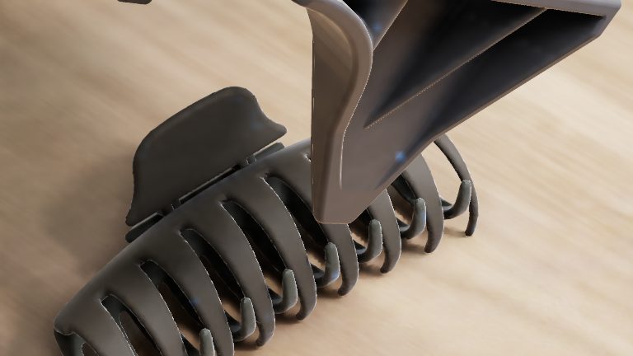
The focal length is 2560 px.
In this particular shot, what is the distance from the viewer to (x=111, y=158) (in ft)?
2.12

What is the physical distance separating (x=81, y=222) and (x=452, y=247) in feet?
0.30

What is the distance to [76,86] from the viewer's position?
662 mm

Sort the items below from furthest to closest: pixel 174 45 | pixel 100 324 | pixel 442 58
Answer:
pixel 174 45 > pixel 100 324 > pixel 442 58

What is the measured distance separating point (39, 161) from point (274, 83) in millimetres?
64

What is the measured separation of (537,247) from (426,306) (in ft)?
0.11

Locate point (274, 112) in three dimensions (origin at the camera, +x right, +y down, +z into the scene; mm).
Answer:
(-11, -17, 655)

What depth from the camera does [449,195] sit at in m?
0.64

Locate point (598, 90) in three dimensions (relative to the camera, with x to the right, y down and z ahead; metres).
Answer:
(0.072, -0.023, 0.657)

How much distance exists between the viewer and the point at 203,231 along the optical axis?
23.40 inches

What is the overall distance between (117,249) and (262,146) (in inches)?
1.82

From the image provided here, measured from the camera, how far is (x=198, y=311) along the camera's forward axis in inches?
23.20

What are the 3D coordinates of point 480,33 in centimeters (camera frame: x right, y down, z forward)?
(3.2, -2.8, 50.4)

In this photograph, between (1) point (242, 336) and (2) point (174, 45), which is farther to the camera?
(2) point (174, 45)

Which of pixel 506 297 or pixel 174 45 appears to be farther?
pixel 174 45

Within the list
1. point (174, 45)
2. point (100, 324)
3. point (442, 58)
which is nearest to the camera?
point (442, 58)

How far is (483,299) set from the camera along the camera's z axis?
2.036ft

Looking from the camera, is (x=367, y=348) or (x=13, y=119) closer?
(x=367, y=348)

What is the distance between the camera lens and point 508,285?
2.043ft

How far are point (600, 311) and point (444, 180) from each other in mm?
54

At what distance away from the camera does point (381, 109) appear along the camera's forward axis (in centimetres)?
51.8

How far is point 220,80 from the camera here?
2.170ft
